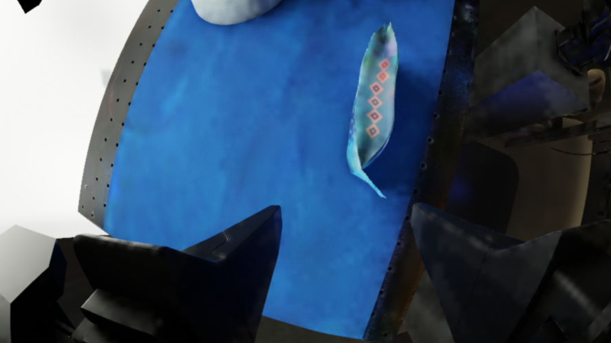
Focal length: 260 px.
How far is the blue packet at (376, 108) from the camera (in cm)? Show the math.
Real span ≈ 3.3 cm
Opposite edges: (352, 106), (394, 110)
Span in pixels = sqrt((394 - 352)^2 + (110 - 106)^2) = 42 px
Distance from the camera = focal length * real span / span in pixels = 260 * 3.3 / 42 = 20.4 cm
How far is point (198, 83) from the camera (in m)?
0.279
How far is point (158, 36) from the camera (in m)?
0.285
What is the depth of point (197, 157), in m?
0.274
